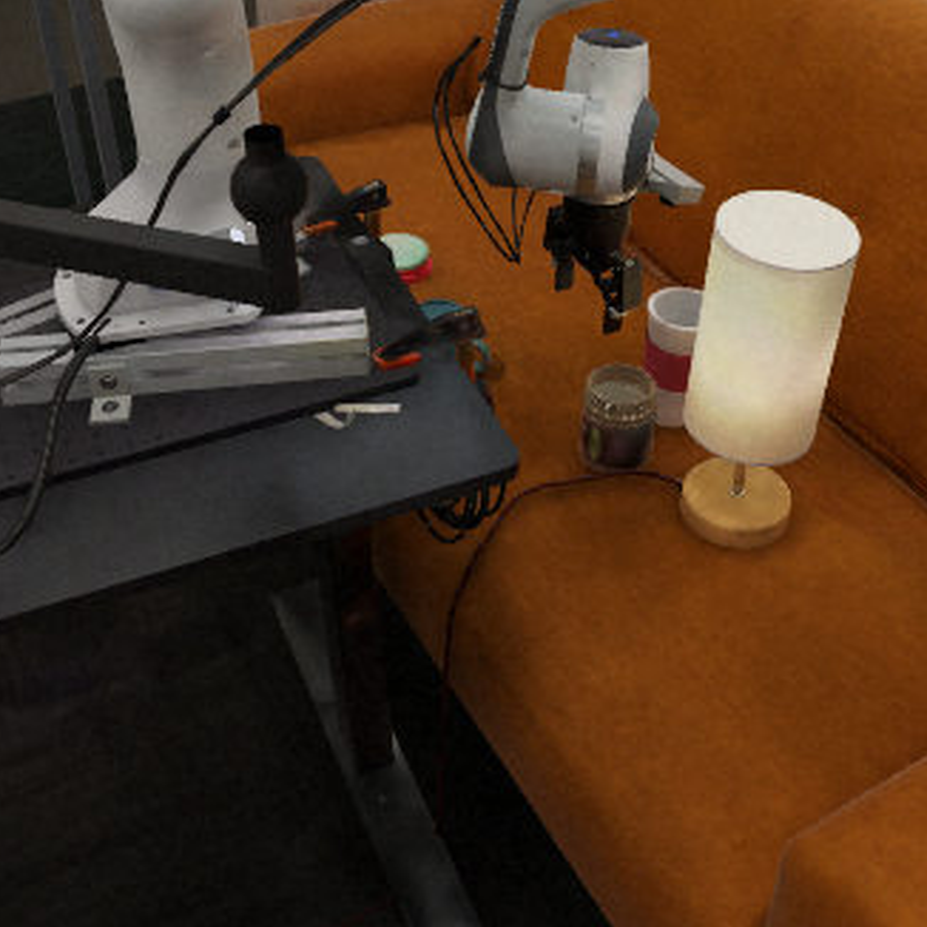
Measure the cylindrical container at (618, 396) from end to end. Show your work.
Real size ≈ 12.5 cm
Endpoints: (618, 364), (618, 472)
Size in pixels = 472 - 364 = 108 px
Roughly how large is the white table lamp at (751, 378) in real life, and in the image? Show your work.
Real size ≈ 39.3 cm
Endpoints: (712, 542), (797, 193)
Size in pixels = √((797 - 712)² + (542 - 193)²) = 359 px
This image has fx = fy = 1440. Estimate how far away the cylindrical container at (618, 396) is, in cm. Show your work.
Depth = focal length · real size / size in pixels = 1440 · 12.5 / 108 = 166.7 cm
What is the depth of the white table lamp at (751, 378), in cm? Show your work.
Depth = focal length · real size / size in pixels = 1440 · 39.3 / 359 = 157.6 cm
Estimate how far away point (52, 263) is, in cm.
81.4
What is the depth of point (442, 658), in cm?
163.9
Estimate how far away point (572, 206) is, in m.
1.53
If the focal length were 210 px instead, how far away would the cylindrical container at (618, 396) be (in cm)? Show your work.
Depth = focal length · real size / size in pixels = 210 · 12.5 / 108 = 24.3 cm
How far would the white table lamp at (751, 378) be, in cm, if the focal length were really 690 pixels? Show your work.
Depth = focal length · real size / size in pixels = 690 · 39.3 / 359 = 75.5 cm
